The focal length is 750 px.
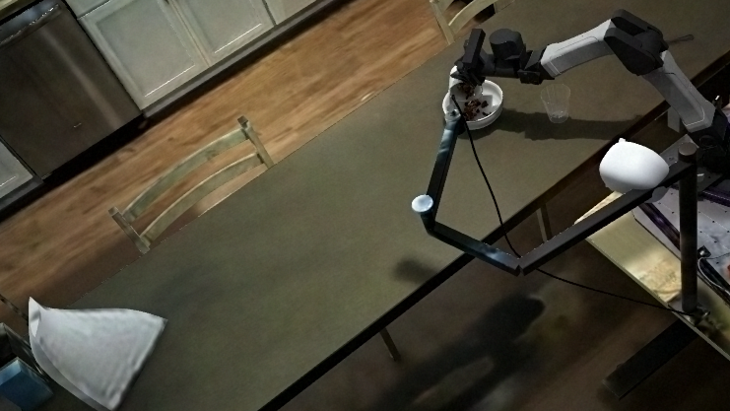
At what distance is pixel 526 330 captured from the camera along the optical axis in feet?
8.544

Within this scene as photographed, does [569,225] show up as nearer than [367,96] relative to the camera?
Yes

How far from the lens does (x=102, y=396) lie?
1728 mm

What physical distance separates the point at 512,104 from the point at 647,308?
976 millimetres

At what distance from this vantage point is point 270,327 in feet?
5.866

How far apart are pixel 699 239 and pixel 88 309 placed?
1408 mm

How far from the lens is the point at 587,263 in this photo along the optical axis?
106.30 inches

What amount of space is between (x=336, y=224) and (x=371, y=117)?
0.384m

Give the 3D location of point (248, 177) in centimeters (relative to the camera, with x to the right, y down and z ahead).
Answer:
(-54.4, -13.0, 352.8)

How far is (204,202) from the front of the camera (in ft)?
11.511

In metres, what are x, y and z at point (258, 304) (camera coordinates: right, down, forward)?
(-0.259, 0.240, 1.844)

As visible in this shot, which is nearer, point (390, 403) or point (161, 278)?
point (161, 278)

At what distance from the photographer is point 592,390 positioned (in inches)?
94.49

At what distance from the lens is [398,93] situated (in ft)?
7.178

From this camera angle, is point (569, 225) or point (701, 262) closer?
point (701, 262)

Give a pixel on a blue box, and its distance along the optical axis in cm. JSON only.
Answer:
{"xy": [33, 394], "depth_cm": 181.6}

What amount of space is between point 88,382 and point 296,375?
0.460 meters

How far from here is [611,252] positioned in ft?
5.644
